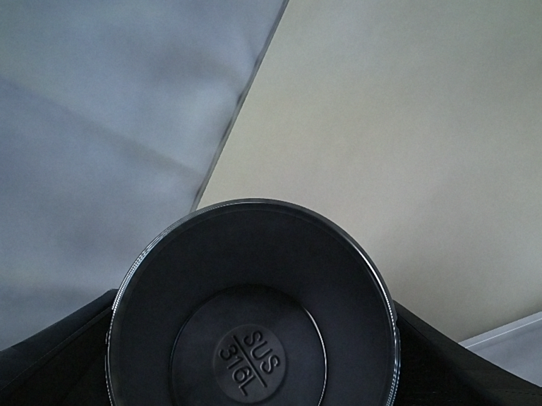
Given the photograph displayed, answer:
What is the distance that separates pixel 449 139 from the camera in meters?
0.25

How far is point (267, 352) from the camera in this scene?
6.48 inches

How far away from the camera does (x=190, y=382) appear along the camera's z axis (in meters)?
0.15

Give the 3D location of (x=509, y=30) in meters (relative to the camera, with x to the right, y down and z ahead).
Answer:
(0.170, -0.123, 0.244)

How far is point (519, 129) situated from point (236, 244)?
20.6cm

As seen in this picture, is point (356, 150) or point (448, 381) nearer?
point (448, 381)

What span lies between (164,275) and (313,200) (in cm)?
20.8

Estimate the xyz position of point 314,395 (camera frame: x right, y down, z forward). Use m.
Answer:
(0.020, 0.088, 0.156)

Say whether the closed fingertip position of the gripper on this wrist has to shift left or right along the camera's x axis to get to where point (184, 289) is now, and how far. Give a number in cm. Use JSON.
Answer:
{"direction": "left", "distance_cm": 3.2}

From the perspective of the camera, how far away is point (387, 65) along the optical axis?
0.30 metres

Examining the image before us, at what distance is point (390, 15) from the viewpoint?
1.025ft

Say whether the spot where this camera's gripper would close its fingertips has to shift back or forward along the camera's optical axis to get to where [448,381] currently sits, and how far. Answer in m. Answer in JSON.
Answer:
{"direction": "back", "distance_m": 0.044}

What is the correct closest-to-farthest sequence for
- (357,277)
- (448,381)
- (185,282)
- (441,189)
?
(448,381) → (357,277) → (185,282) → (441,189)

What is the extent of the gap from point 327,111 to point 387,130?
6.7 cm

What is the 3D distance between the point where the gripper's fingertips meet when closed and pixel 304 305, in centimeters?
6.3

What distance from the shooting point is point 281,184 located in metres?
0.34

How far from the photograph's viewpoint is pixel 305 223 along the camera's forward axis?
123mm

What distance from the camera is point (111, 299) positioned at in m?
0.10

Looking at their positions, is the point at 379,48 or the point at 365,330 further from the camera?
the point at 379,48

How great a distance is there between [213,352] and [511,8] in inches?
11.98

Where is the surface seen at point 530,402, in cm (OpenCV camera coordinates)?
(4.8, 3.7, 6.4)

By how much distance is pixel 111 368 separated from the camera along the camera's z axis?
8.8cm

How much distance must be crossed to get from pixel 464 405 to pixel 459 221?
18.9 centimetres

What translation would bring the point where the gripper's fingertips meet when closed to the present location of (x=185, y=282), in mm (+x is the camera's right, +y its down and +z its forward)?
(-31, -6, 26)

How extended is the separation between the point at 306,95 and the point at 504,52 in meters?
0.17

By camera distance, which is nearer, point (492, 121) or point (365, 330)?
point (365, 330)

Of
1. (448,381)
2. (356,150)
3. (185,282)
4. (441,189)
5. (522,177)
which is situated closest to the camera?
(448,381)
